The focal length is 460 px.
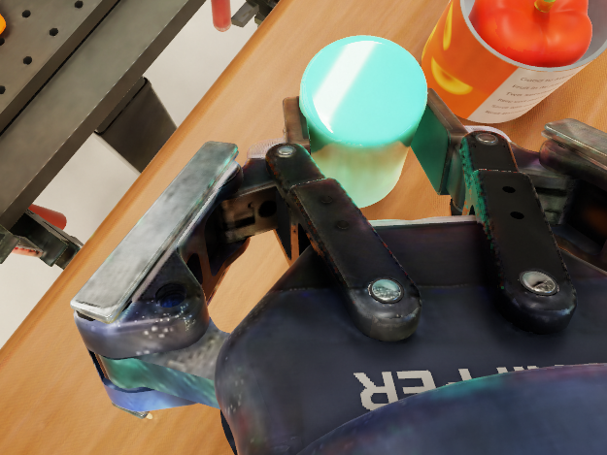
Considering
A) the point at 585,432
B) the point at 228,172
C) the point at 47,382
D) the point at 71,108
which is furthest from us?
the point at 71,108

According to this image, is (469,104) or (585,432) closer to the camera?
(585,432)

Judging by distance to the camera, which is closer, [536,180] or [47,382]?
[536,180]

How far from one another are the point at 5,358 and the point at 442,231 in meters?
0.21

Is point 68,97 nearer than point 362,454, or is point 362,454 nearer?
point 362,454

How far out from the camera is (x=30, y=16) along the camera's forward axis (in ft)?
0.90

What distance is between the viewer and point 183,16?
0.30 metres

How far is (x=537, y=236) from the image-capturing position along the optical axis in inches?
3.51

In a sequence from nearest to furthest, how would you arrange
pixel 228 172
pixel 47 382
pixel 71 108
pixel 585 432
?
pixel 585 432, pixel 228 172, pixel 47 382, pixel 71 108

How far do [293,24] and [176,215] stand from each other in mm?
188

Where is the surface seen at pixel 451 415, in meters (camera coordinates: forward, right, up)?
(0.045, 0.013, -0.017)

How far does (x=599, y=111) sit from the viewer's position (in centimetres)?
24.6

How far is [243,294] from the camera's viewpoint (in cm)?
22.0

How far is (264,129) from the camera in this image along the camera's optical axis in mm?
234

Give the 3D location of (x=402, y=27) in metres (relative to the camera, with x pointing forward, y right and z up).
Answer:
(0.248, 0.055, 0.112)

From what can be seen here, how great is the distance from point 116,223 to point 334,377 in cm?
18.0

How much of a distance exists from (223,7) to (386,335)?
42.0 cm

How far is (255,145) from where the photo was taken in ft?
0.45

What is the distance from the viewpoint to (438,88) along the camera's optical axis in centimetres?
23.3

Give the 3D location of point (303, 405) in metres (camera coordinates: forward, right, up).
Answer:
(0.071, 0.000, -0.026)

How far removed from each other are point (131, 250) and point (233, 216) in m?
0.04

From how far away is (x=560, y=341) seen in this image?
0.261 feet

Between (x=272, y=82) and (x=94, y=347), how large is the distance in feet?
0.61
